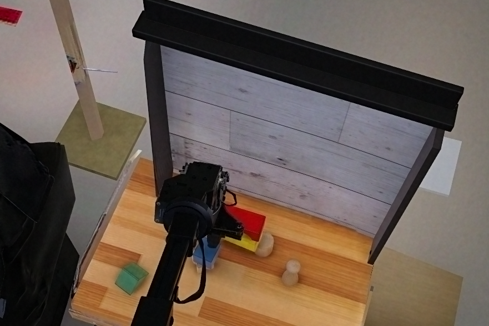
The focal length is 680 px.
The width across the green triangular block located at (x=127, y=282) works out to 3.3 cm.
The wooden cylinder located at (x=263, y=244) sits 97.8 cm from the camera.
